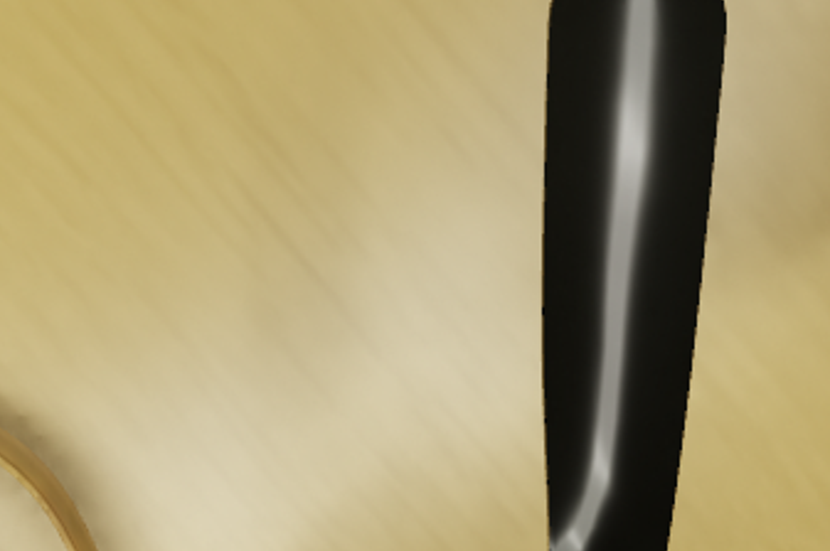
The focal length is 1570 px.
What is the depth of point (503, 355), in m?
0.246
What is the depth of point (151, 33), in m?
0.231
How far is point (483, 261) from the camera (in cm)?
24.2
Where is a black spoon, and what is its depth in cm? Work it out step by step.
Position in the image: (663, 20)
Opposite edges: (542, 329), (696, 335)
Apparent size = √((696 − 542)² + (335 − 329)²) = 154 px
Real size ≈ 1.5 cm
Distance from the camera = focal length × real size ÷ apparent size = 1570 × 1.5 ÷ 154 = 15.3 cm
